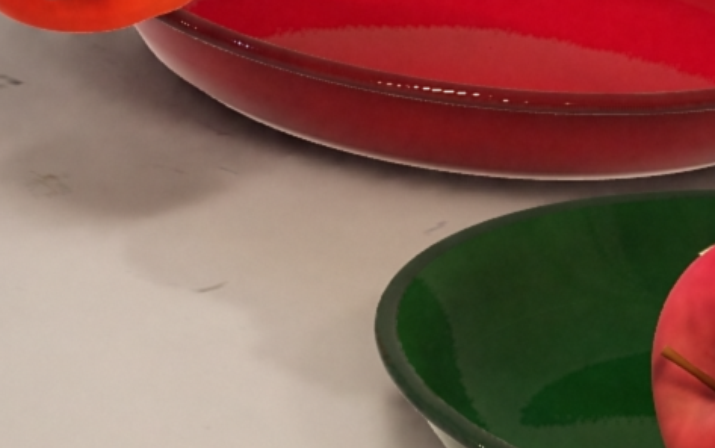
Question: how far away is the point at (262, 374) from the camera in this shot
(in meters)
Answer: 1.50

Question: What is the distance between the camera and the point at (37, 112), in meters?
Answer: 1.67

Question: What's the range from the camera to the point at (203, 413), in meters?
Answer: 1.47

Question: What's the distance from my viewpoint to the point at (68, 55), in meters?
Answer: 1.71

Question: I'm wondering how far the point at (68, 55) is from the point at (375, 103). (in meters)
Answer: 0.13

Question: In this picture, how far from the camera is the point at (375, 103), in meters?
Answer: 1.62

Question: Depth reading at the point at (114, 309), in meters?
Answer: 1.53

